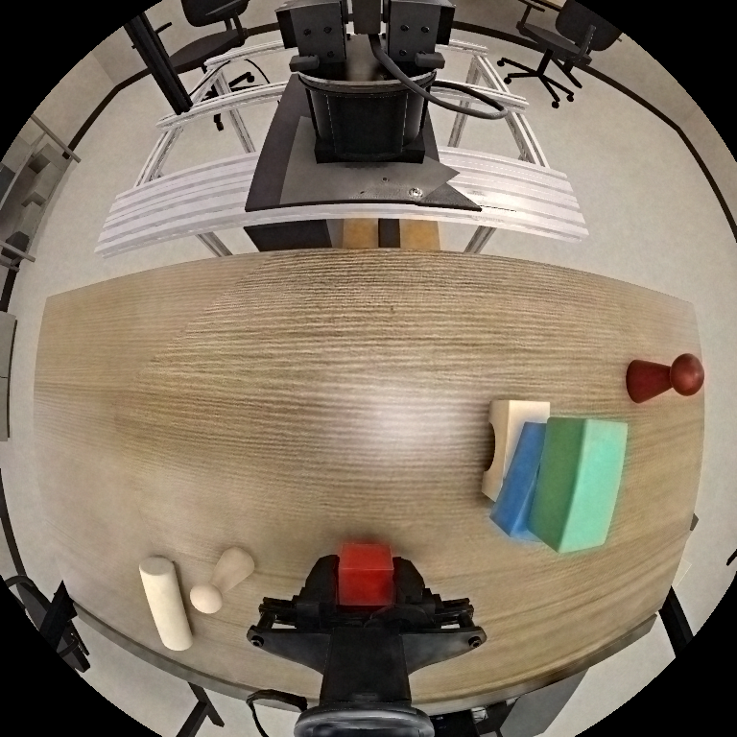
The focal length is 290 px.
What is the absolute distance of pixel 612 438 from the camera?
87mm

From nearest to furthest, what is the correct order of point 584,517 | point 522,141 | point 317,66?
point 584,517
point 317,66
point 522,141

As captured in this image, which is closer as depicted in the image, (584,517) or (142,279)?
(584,517)

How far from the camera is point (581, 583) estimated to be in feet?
0.512

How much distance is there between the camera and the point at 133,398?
0.178 meters

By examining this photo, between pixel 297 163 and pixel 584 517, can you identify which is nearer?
pixel 584 517

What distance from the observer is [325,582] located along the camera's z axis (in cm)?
11.3

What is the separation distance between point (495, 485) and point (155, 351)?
254mm

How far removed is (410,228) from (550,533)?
84.0 centimetres

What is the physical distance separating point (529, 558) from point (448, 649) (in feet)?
0.408

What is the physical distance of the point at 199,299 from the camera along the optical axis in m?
0.187

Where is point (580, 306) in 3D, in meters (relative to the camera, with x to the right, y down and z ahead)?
(0.168, -0.049, 0.185)

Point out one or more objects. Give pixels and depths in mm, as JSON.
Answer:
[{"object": "natural wood bridge block", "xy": [519, 411], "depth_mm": 147}, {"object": "blue block", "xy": [525, 470], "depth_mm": 125}, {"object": "green block", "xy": [577, 477], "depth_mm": 87}, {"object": "natural wood cylinder", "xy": [160, 583], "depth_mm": 135}]

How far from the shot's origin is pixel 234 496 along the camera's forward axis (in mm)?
170

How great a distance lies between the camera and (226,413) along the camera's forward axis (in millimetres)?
177

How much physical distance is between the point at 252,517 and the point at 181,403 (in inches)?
3.71

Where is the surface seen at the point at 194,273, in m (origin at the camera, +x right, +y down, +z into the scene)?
(-0.135, -0.073, 0.189)

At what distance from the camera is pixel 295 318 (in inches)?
7.24
